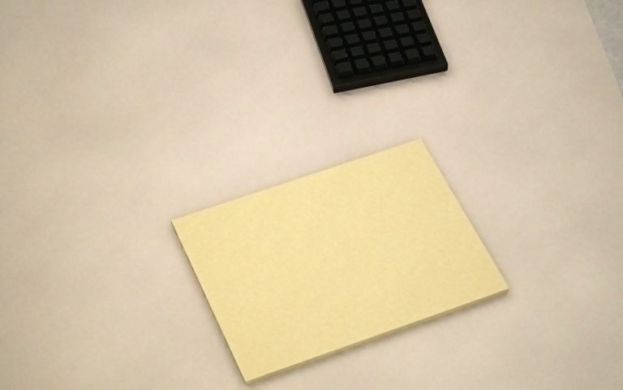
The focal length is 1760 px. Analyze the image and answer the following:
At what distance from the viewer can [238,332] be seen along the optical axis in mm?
1713

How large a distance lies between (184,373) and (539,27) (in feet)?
1.938

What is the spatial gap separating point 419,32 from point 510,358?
42.2cm

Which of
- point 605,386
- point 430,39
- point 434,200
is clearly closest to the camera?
point 605,386

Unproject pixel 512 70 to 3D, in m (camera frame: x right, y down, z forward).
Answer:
(0.220, -0.136, 1.933)

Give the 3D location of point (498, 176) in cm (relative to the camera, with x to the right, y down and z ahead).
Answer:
(19.5, -1.9, 184.1)

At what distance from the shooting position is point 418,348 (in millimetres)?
1709

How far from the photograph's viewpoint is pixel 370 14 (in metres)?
1.964

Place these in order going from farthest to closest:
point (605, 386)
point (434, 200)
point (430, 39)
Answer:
1. point (430, 39)
2. point (434, 200)
3. point (605, 386)

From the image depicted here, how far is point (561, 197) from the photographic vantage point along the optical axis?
5.980 feet

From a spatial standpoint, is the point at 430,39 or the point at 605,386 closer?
the point at 605,386

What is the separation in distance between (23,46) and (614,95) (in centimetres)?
65.2

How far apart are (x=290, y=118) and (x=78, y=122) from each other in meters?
0.227

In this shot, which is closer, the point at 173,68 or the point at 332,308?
the point at 332,308

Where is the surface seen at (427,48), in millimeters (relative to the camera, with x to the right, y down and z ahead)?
(126, -160, 1927)

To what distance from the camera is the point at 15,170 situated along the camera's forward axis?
185.1 cm

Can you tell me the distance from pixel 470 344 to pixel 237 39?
1.544 feet

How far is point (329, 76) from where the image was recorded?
191.4 cm

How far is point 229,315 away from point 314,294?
3.39 inches

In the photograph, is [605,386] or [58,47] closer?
[605,386]

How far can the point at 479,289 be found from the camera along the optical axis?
174.2cm

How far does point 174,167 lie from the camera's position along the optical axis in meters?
1.851

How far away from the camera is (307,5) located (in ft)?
6.493
